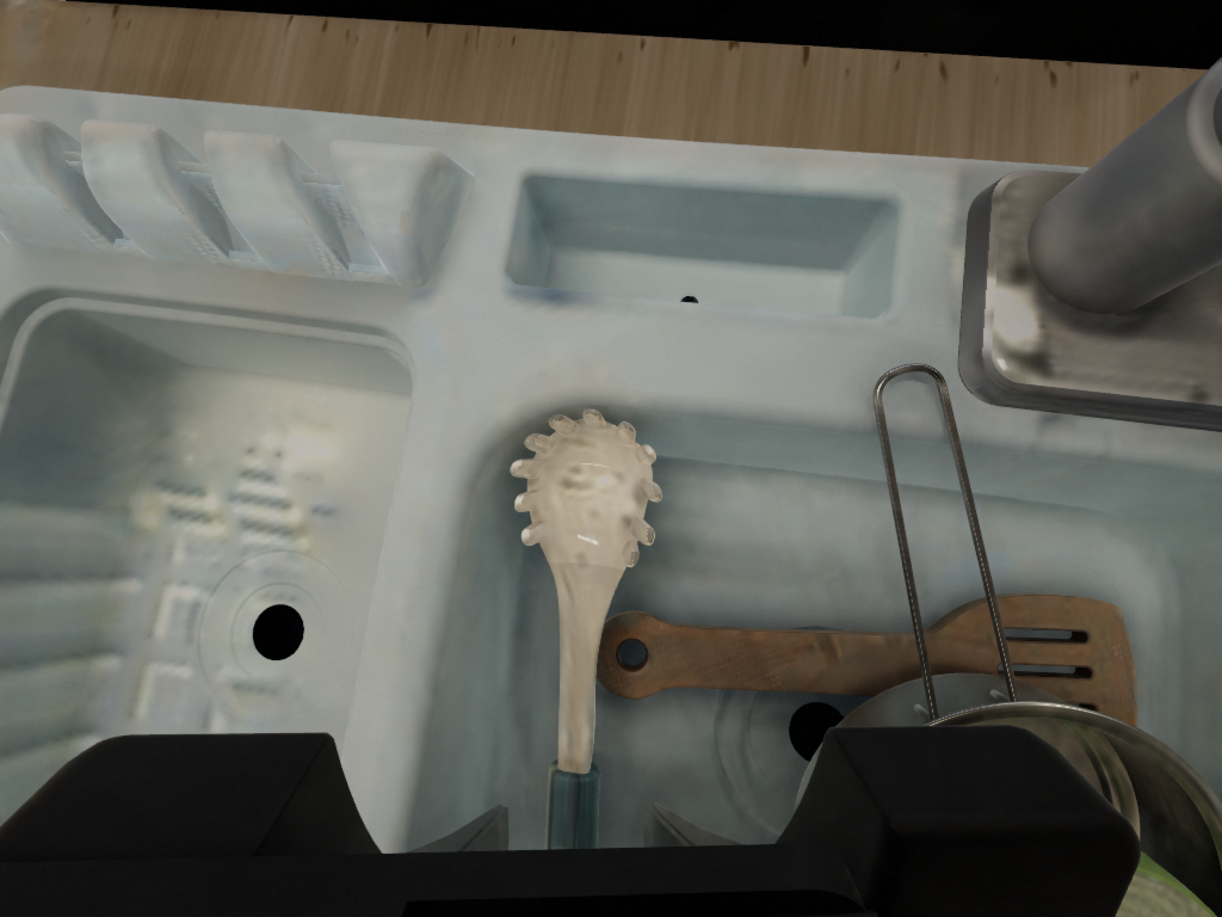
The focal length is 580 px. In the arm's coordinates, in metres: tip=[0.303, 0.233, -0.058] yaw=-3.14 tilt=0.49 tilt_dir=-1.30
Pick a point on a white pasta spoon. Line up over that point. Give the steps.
White pasta spoon: pixel (588, 553)
Going straight down, the gripper lands at: (583, 794)
Gap right in the picture ~ 0.001 m
Gap up in the picture ~ 0.065 m
Picture right, in the arm's axes = (cos(yaw), sin(yaw)) = (cos(-3.14), sin(-3.14)) = (-1.000, -0.002)
Picture up, in the arm's axes = (-sin(yaw), cos(yaw)) = (0.002, -1.000)
Move = gap right * picture right + gap up * picture up = 0.001 * (-1.000, -0.002) + 0.065 * (0.002, -1.000) = (-0.001, -0.065) m
Target = tip + move = (0.303, 0.233) + (-0.001, -0.065) = (0.302, 0.168) m
Distance to move = sqrt((-0.001)**2 + (-0.065)**2) = 0.065 m
Lined up to begin with (within 0.02 m)? 0.065 >= 0.02, so no
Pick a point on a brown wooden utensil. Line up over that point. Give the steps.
Brown wooden utensil: pixel (691, 650)
Going straight down, the gripper lands at: (583, 794)
Gap right in the picture ~ 0.030 m
Gap up in the picture ~ 0.036 m
Picture right, in the arm's axes = (cos(yaw), sin(yaw)) = (cos(-3.14), sin(-3.14)) = (-1.000, -0.002)
Picture up, in the arm's axes = (-sin(yaw), cos(yaw)) = (0.002, -1.000)
Move = gap right * picture right + gap up * picture up = 0.030 * (-1.000, -0.002) + 0.036 * (0.002, -1.000) = (-0.030, -0.036) m
Target = tip + move = (0.303, 0.233) + (-0.030, -0.036) = (0.273, 0.197) m
Distance to move = sqrt((-0.030)**2 + (-0.036)**2) = 0.047 m
Lined up to begin with (within 0.02 m)? 0.047 >= 0.02, so no
